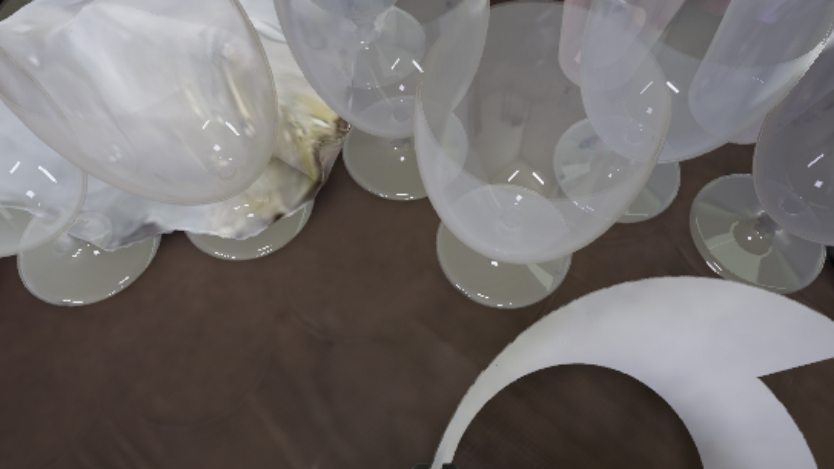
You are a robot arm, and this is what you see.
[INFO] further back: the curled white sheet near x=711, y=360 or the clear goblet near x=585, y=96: clear goblet
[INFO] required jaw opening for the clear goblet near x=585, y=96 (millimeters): 76
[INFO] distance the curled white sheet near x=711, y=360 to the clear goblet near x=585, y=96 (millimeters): 102
